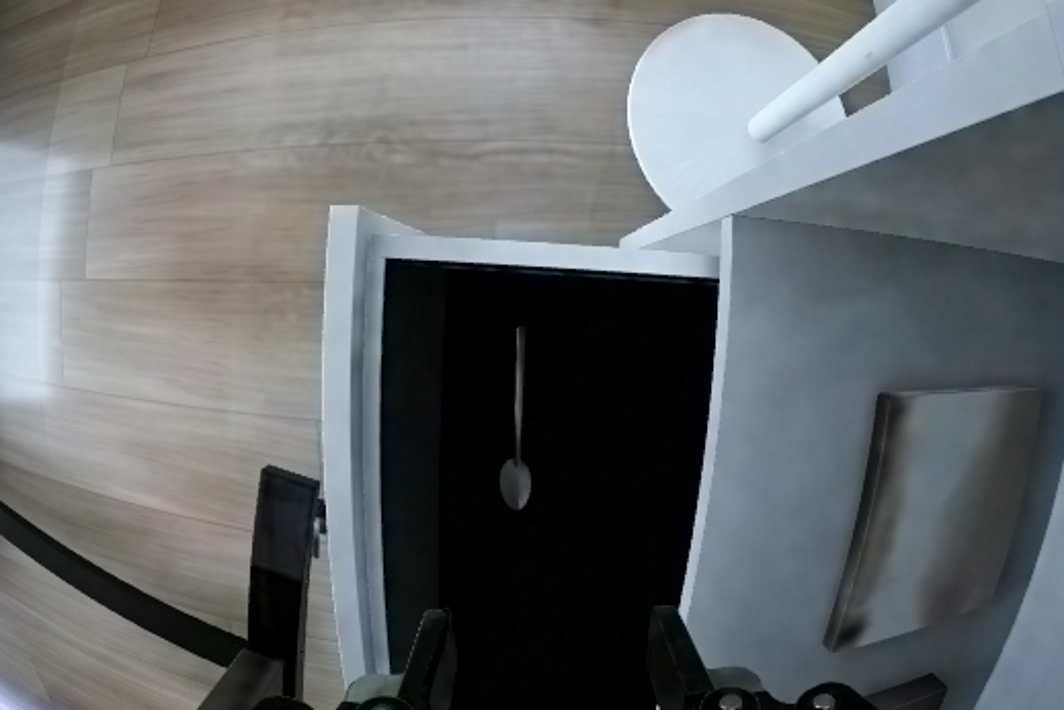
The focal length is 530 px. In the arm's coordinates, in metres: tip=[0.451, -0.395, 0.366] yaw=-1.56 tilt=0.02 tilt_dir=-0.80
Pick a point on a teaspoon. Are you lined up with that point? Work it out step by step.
Teaspoon: at (513, 493)
Spot straight below the gripper: (531, 395)
Offset right in the picture ≈ -0.017 m
Offset up in the picture ≈ -0.091 m
Picture right, in the arm's axes = (cos(yaw), sin(yaw)) = (cos(-1.56), sin(-1.56)) = (0.011, -1.000)
Picture up, in the arm's axes = (-sin(yaw), cos(yaw)) = (1.000, 0.011)
Move = offset right × picture right + offset up × picture up = -0.017 × (0.011, -1.000) + (-0.091) × (1.000, 0.011) = (-0.091, 0.016) m
Target = tip + move = (0.451, -0.395) + (-0.091, 0.016) = (0.360, -0.379) m
Length of the move = √((-0.091)² + 0.016²) = 0.092 m
Lined up (within 0.02 m)? 0.092 ≥ 0.02, so no
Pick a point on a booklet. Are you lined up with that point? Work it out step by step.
Booklet: at (890, 583)
Spot straight below the gripper: (531, 395)
Offset right in the picture ≈ 0.201 m
Offset up in the picture ≈ -0.075 m
Picture right, in the arm's axes = (cos(yaw), sin(yaw)) = (cos(-1.56), sin(-1.56)) = (0.011, -1.000)
Picture up, in the arm's axes = (-sin(yaw), cos(yaw)) = (1.000, 0.011)
Move = offset right × picture right + offset up × picture up = 0.201 × (0.011, -1.000) + (-0.075) × (1.000, 0.011) = (-0.073, -0.202) m
Target = tip + move = (0.451, -0.395) + (-0.073, -0.202) = (0.378, -0.597) m
Length of the move = √((-0.073)² + (-0.202)²) = 0.215 m
Lined up (within 0.02 m)? 0.215 ≥ 0.02, so no
